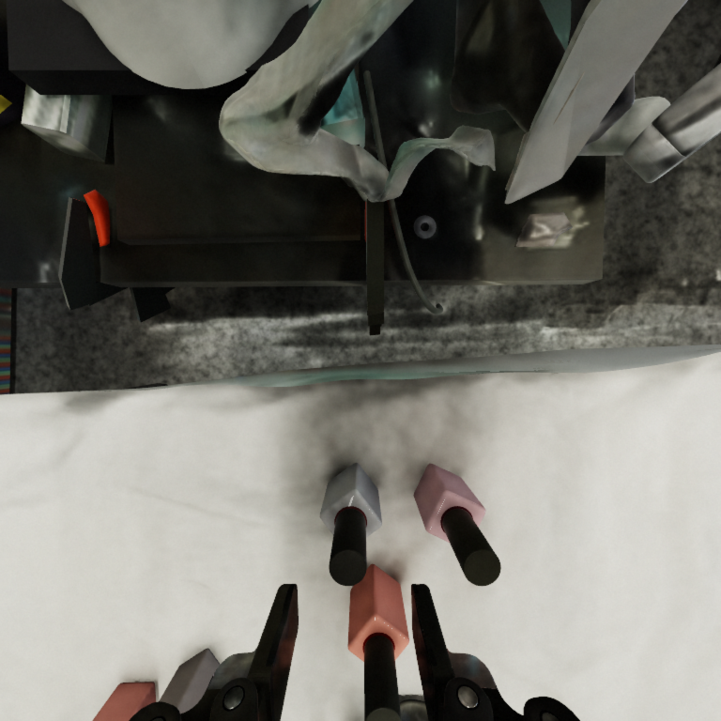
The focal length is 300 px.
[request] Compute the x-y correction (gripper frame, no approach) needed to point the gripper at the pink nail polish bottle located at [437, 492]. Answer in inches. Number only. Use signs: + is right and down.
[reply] (1.9, -0.9)
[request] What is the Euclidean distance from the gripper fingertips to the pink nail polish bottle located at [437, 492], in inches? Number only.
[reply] 2.8
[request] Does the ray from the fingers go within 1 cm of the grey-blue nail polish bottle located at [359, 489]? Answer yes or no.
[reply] no
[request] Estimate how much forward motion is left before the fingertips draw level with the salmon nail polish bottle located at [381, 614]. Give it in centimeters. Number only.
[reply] 4.6
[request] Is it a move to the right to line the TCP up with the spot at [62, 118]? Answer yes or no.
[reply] no
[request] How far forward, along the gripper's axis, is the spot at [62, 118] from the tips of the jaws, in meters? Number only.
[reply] 0.115
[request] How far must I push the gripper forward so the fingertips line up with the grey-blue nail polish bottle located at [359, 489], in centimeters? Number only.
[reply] 4.6
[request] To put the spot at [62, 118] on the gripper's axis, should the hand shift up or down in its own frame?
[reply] up
